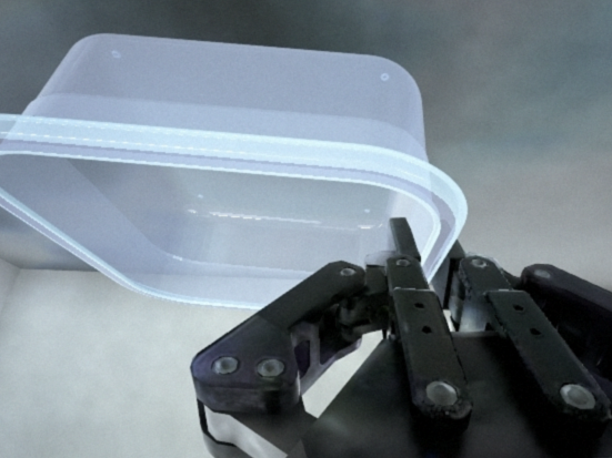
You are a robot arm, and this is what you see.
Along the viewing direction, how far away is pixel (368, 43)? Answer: 15.0 centimeters
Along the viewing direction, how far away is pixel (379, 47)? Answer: 15.1 centimeters
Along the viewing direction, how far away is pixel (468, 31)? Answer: 13.9 centimeters
